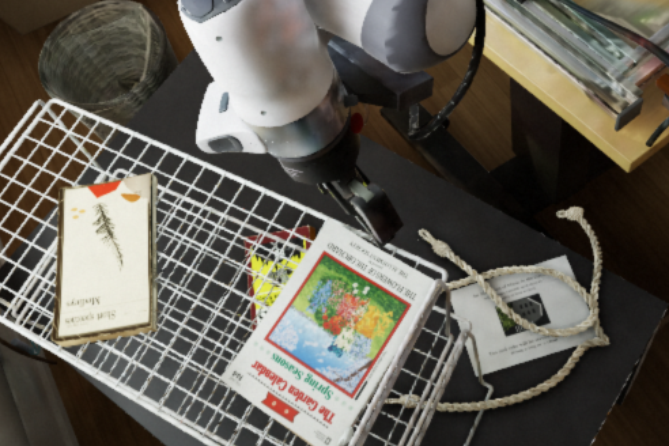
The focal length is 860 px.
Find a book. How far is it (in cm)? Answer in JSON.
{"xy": [318, 312], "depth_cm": 84.6}
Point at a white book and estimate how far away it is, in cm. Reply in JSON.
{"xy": [105, 242], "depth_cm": 92.5}
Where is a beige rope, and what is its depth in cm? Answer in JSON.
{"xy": [484, 405], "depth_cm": 113.8}
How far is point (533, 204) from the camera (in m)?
1.683
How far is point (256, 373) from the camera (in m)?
0.827
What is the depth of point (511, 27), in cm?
109.8
